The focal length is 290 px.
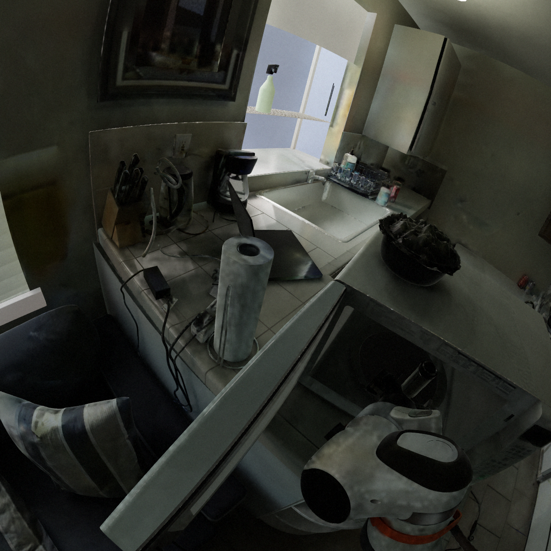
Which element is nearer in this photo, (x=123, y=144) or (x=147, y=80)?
(x=147, y=80)

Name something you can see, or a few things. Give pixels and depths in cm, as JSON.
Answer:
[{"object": "black bowl", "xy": [404, 239], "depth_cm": 43.7}, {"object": "striped pillow", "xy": [109, 459], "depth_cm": 54.6}, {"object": "knife block", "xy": [119, 207], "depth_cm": 73.6}]

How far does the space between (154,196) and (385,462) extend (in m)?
1.09

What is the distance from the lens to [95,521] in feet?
1.76

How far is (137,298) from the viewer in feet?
2.53

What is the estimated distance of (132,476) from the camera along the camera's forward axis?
0.60m

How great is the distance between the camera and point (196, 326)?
63.6cm

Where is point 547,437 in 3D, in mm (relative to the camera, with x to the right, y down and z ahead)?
(471, 281, 275)

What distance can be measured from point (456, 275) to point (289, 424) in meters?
0.48

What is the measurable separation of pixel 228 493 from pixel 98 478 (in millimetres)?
367

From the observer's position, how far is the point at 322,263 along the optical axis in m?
1.03

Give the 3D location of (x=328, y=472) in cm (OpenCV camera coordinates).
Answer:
(5.0, 18.4, 22.0)

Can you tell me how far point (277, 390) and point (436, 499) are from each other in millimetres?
195

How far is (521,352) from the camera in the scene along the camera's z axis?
0.38 m

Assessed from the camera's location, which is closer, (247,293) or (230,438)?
(230,438)

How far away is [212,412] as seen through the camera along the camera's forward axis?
232 mm

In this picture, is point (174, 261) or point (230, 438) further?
point (174, 261)

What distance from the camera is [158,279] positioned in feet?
2.42
